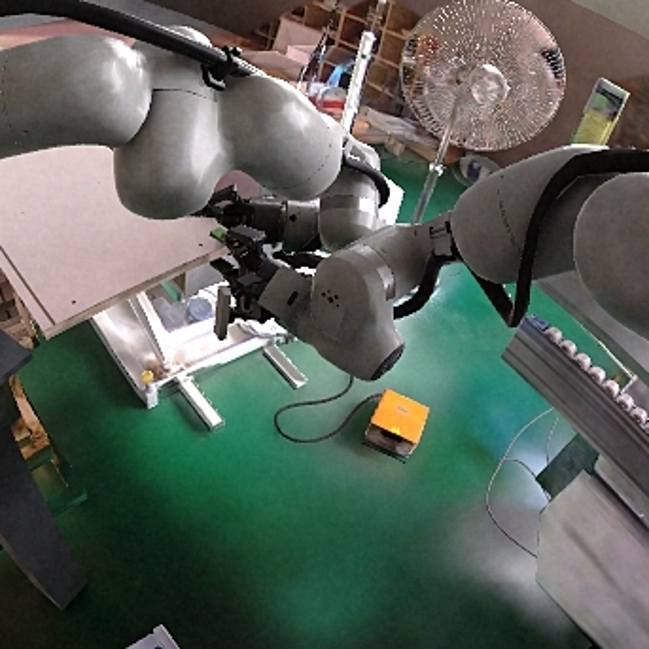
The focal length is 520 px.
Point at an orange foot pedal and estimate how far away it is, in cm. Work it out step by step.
Position in the image: (392, 428)
Edges: (384, 453), (409, 399)
Apparent size = √((409 − 384)² + (453 − 399)²) = 60 px
Real size ≈ 21.6 cm
Depth = focal length × real size / apparent size = 520 × 21.6 / 60 = 187.2 cm
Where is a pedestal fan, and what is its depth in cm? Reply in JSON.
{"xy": [468, 74], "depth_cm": 180.4}
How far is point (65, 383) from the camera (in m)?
1.781
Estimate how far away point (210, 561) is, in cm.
148.5
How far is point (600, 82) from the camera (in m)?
0.884
